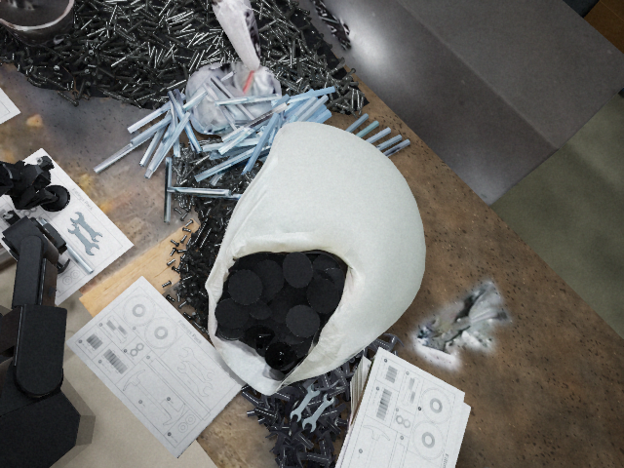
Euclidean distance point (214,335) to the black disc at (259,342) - 0.3 ft.
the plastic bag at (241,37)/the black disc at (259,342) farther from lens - The plastic bag.
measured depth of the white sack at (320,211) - 3.5 ft.
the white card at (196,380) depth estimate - 4.0 ft.
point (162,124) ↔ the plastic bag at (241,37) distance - 1.1 ft.
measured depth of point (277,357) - 3.9 ft.
